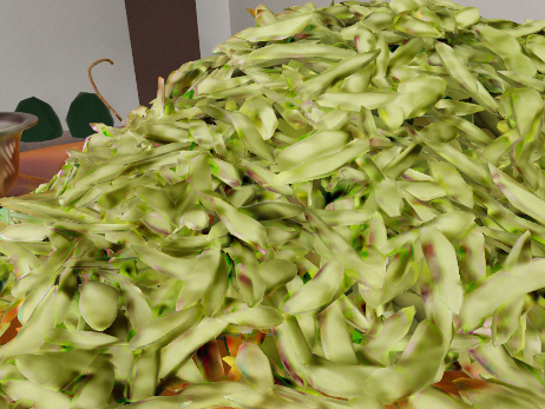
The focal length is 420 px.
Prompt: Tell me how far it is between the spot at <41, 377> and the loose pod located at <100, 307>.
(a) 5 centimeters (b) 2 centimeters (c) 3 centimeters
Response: (c) 3 centimeters

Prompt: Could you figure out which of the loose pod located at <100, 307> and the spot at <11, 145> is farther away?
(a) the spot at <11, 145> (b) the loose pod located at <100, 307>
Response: (a) the spot at <11, 145>

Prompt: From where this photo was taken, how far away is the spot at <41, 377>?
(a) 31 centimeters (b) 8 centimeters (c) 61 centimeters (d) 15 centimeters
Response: (d) 15 centimeters

